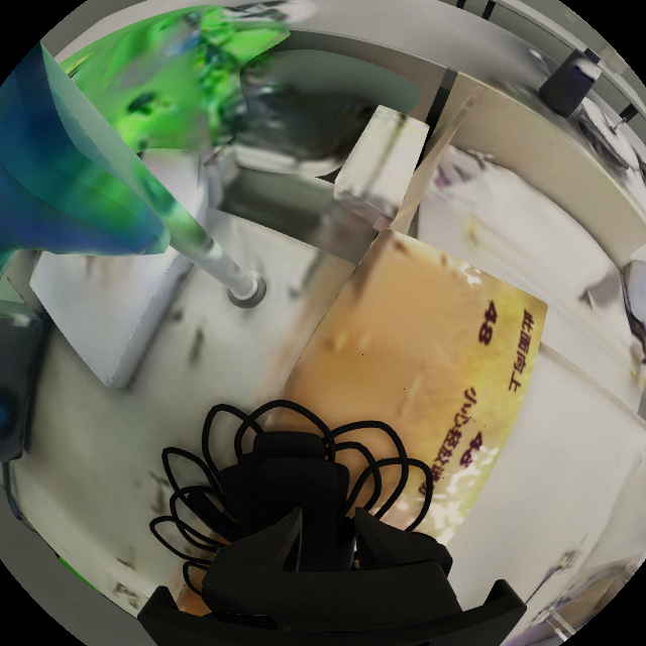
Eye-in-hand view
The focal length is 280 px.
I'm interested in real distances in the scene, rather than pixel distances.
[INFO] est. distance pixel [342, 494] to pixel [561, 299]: 39cm.
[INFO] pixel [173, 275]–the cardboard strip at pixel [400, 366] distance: 18cm.
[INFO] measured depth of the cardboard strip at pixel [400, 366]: 19cm.
